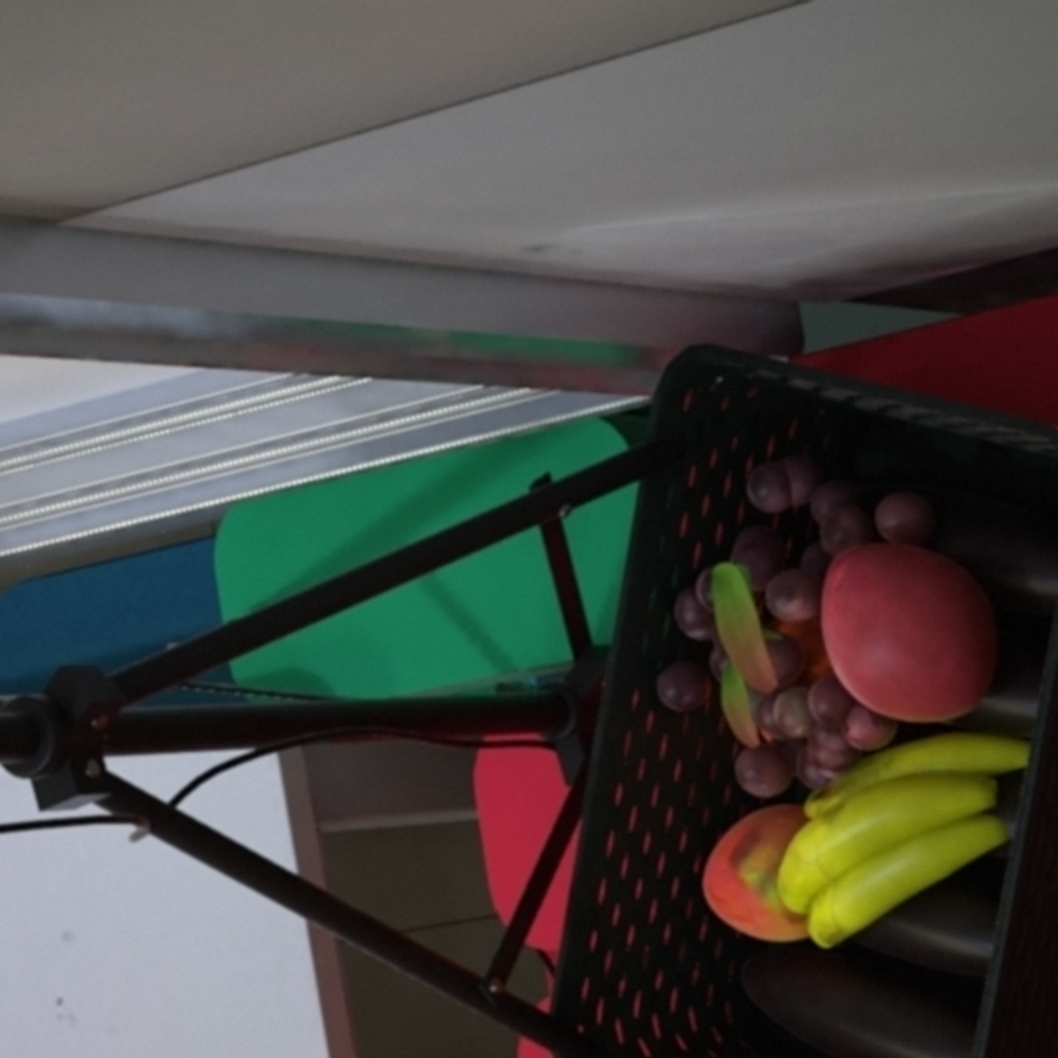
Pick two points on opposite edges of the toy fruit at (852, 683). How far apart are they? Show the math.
True size ≈ 21.7 cm
Edge pixels: (832, 479), (877, 917)
Apparent size = √((877 − 832)² + (917 − 479)²) = 440 px
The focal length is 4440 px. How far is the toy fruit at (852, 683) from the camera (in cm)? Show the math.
Depth = focal length × true size / apparent size = 4440 × 21.7 / 440 = 219.0 cm
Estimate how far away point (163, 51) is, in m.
1.534
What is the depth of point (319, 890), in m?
2.113
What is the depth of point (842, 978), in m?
2.207
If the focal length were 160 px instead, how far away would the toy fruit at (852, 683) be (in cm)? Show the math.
Depth = focal length × true size / apparent size = 160 × 21.7 / 440 = 7.9 cm
